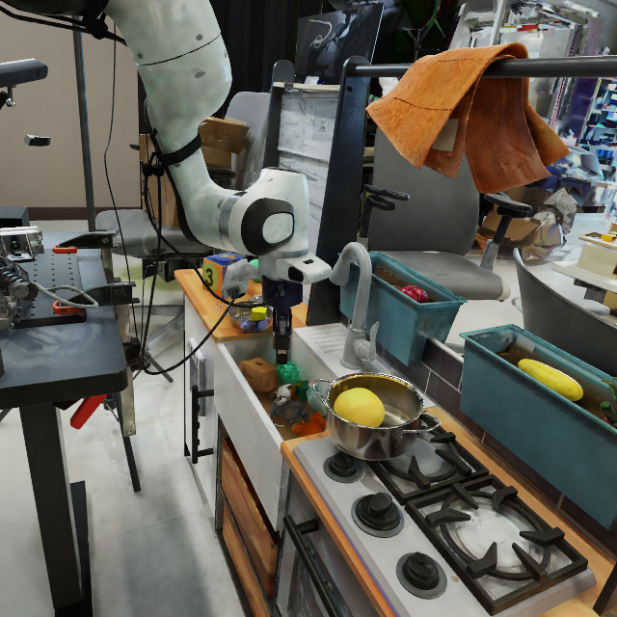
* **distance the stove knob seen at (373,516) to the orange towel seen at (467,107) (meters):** 0.490
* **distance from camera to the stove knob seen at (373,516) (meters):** 0.521
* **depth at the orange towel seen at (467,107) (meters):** 0.585
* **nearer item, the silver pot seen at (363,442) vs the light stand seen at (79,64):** silver pot
